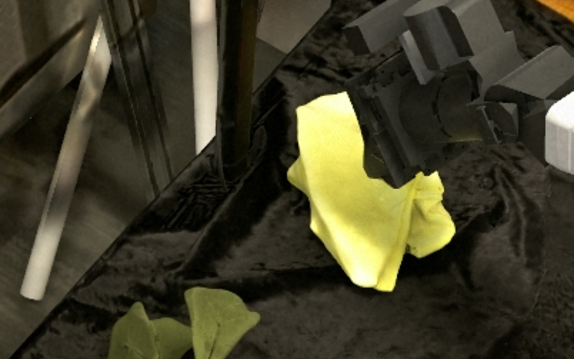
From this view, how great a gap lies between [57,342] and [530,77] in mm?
475

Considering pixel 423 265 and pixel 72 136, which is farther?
pixel 72 136

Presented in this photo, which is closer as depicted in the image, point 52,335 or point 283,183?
point 52,335

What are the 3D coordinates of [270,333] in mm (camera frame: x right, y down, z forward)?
(-14, 132, 1778)

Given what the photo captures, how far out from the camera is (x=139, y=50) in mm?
2621

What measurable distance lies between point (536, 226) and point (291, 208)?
0.220 metres

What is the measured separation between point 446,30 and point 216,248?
1.096ft

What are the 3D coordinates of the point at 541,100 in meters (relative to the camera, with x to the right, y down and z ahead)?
(0.190, -0.059, 1.549)

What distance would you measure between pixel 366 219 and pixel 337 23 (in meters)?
0.270

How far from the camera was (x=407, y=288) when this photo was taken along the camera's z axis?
5.957ft

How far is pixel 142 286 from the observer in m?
1.801

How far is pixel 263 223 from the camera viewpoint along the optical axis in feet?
6.082

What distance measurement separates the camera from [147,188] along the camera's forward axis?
282.7 cm

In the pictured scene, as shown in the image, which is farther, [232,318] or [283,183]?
[283,183]

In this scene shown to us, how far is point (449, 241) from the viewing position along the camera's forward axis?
6.025ft

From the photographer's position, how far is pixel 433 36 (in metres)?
1.614

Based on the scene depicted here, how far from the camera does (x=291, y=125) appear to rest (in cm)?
193.1
